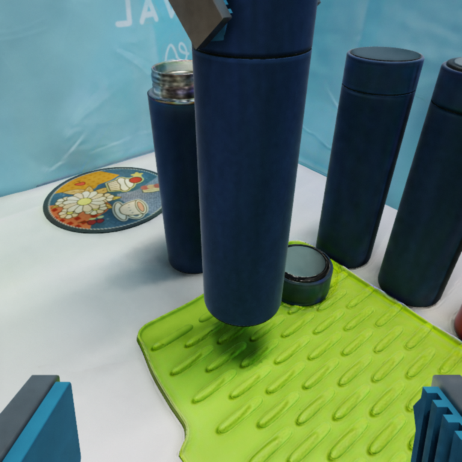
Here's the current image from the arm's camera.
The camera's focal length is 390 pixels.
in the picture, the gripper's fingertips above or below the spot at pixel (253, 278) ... below
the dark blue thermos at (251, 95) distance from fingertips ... 5.9 in
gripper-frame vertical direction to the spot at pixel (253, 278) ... down
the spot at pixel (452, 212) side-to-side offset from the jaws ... right by 7.1 in
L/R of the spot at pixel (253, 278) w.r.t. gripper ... right
